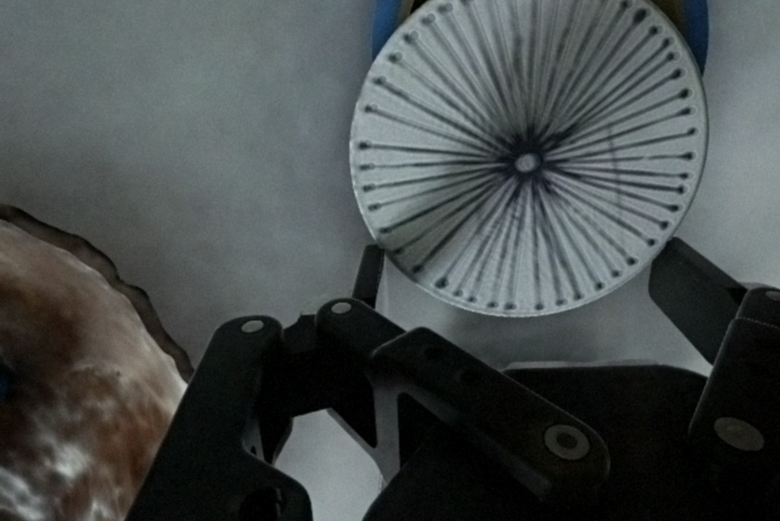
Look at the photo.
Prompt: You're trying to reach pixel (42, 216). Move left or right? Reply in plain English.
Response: To reach pixel (42, 216), the hand has to go left.

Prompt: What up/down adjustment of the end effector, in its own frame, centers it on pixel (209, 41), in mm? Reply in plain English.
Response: The up/down offset of pixel (209, 41) from the tool axis, in the gripper's frame, is 69mm up.

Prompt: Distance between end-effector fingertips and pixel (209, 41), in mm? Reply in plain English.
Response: The gap between the jaw tips and pixel (209, 41) is about 122mm.

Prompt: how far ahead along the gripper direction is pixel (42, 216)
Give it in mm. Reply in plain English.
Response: The approach-axis offset between the TCP and pixel (42, 216) is 15mm.

